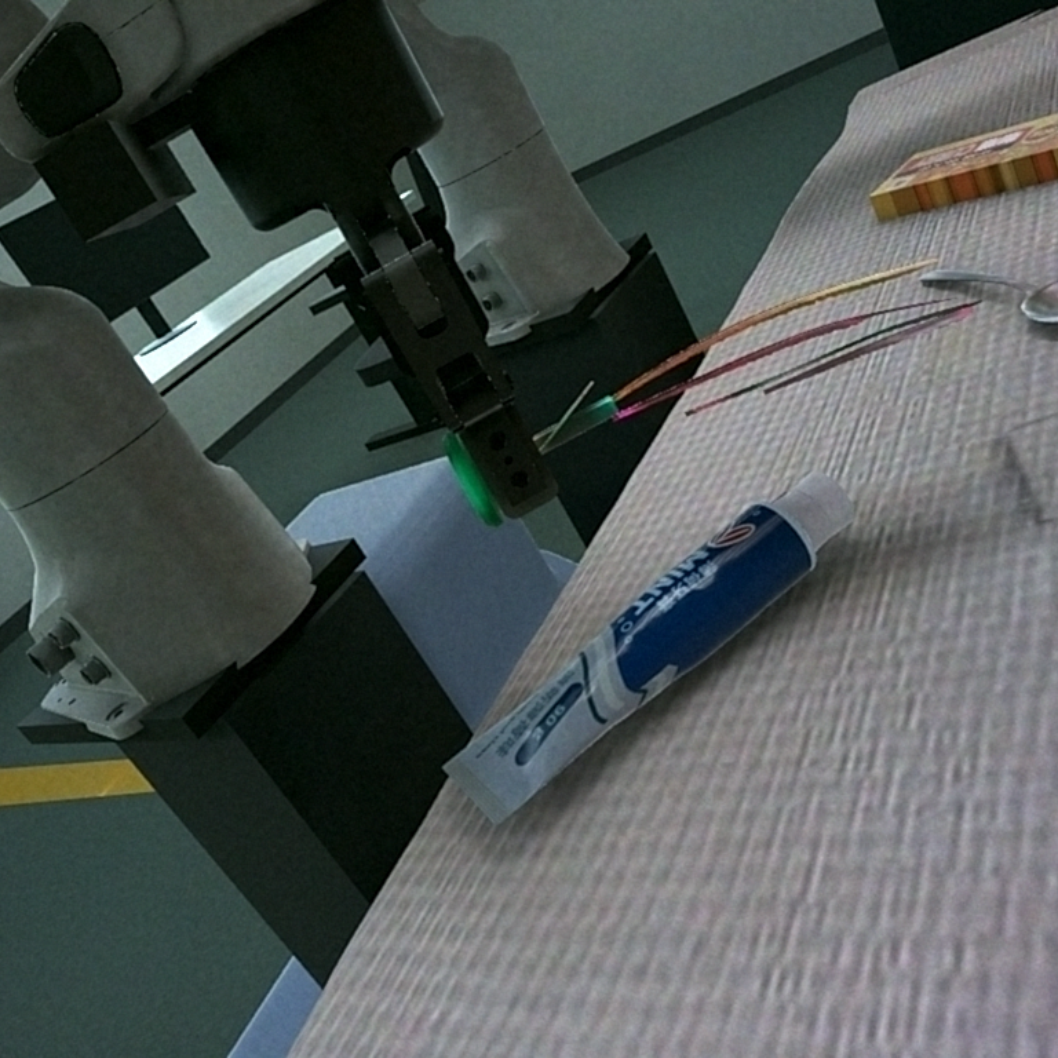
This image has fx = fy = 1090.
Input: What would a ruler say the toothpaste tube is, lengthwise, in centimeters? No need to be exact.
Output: About 19 centimeters
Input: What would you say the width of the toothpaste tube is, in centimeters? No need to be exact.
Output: About 3 centimeters
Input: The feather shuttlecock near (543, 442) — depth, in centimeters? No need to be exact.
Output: About 41 centimeters
